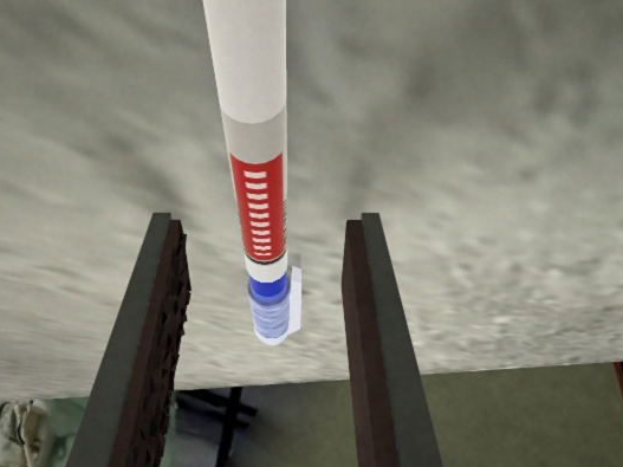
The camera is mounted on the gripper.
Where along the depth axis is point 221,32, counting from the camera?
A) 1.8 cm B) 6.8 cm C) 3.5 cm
B

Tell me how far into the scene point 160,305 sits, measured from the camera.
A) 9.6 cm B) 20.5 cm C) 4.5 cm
A

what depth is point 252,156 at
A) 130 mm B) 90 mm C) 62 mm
B

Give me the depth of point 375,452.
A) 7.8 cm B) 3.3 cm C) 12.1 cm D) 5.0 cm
A

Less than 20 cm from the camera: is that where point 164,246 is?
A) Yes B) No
A

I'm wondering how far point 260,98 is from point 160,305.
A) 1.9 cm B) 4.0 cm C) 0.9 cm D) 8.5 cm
B

